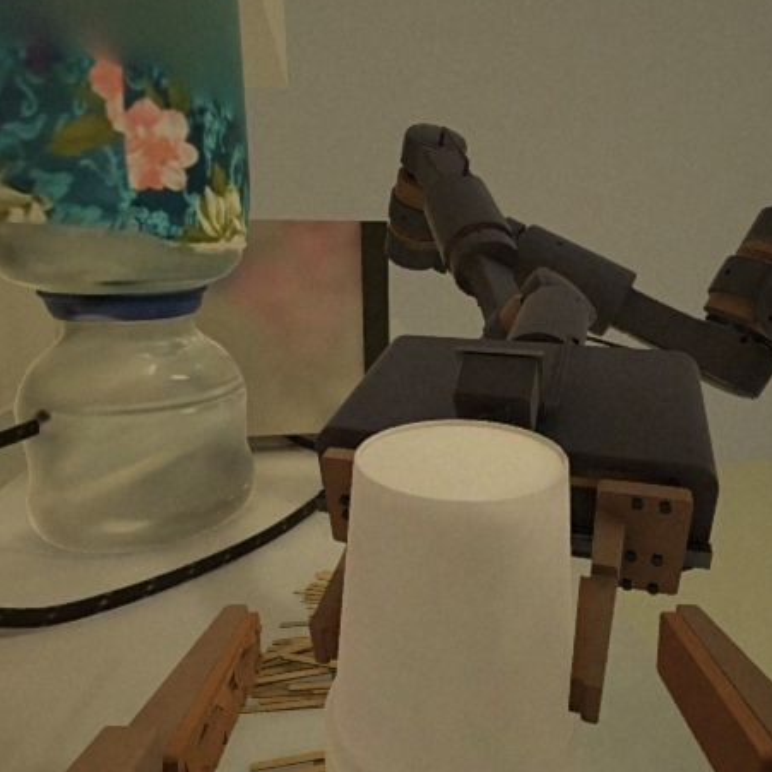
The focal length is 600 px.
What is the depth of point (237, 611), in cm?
10.8
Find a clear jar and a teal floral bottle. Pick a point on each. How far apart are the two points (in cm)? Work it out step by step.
Clear jar: at (108, 408), depth ≈ 58.5 cm
Teal floral bottle: at (43, 106), depth ≈ 50.4 cm
Offset across the image ≈ 25.6 cm
Depth offset = 58.5 - 50.4 = 8.1 cm
Straight-line distance = √(offset across the image² + depth offset²) = √(25.6² + 8.1²) = 26.9 cm
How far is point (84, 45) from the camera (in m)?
0.499
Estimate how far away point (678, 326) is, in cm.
56.5
